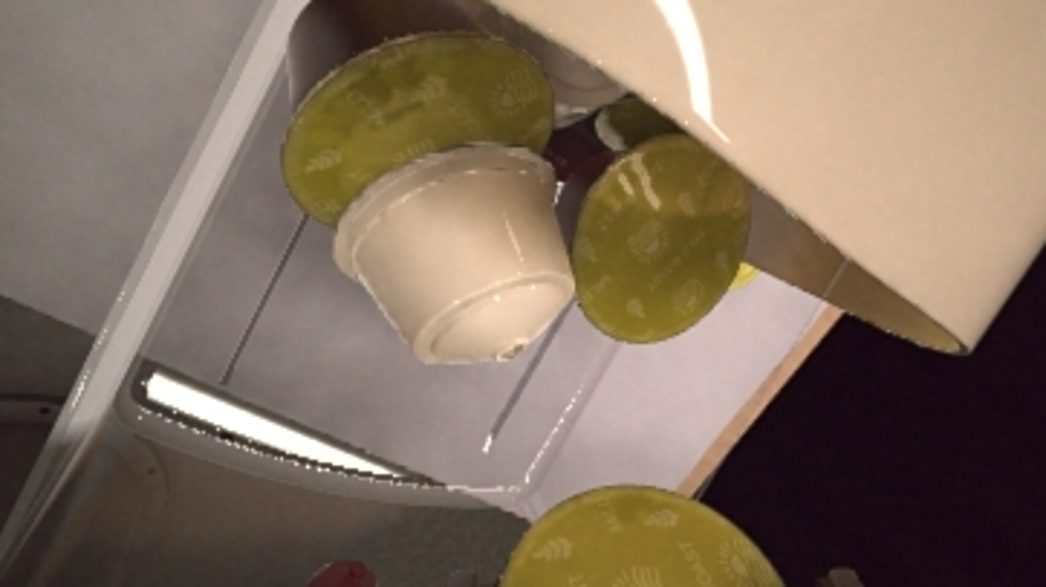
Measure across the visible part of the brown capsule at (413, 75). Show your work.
Actual span ≈ 3.7 cm
Edge pixels: (289, 120), (508, 41)
Apparent span = √((508 − 289)² + (120 − 41)²) = 233 px
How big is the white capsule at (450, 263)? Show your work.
Actual span ≈ 5.0 cm
Edge pixels: (387, 318), (554, 174)
Apparent span = √((554 − 387)² + (318 − 174)²) = 221 px
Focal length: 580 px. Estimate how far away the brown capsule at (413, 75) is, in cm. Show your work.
Depth = focal length × actual span ÷ apparent span = 580 × 3.7 ÷ 233 = 9.2 cm
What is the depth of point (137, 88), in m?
0.192
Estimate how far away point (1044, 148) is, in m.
0.070
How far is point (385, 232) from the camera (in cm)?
11.1
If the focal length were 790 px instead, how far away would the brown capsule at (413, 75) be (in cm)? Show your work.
Depth = focal length × actual span ÷ apparent span = 790 × 3.7 ÷ 233 = 12.5 cm
